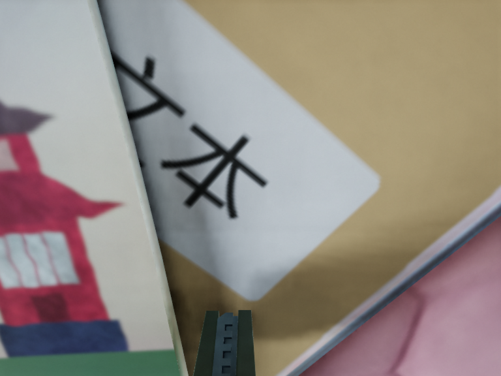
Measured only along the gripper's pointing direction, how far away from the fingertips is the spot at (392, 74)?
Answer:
0.6 in.
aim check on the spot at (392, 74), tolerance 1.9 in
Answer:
nope
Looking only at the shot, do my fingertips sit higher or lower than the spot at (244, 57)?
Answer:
In the shot, the fingertips appear lower than the spot at (244, 57).
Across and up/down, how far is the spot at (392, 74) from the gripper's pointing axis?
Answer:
The gripper should go 1.5 in to the right and 2.8 in up.
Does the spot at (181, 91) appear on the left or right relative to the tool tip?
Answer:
Hmm, left.
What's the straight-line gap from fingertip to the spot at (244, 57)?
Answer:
Around 3.0 in, I'd say.
